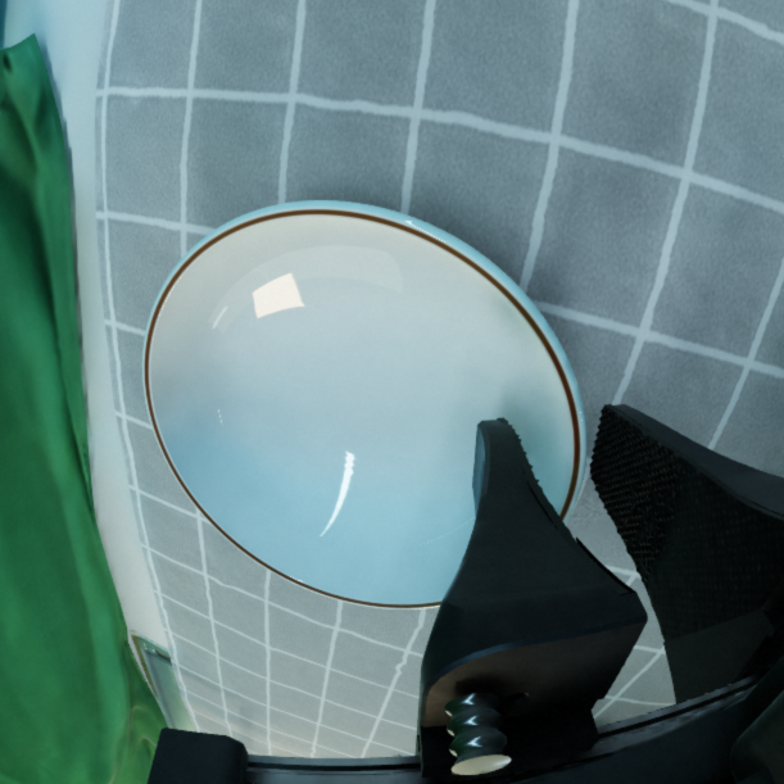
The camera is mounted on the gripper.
vertical offset of the surface at (126, 680) from the tool axis in the end effector's frame in millimetres?
down: 321

Camera view: the surface at (144, 489) left or right of the gripper?
left

Looking down the gripper's axis, how far ahead of the tips is the surface at (144, 489) in millimetres? Digits only.
93

What left-right shift would put the TCP in line with the surface at (126, 680) in millimetres?
left: 239

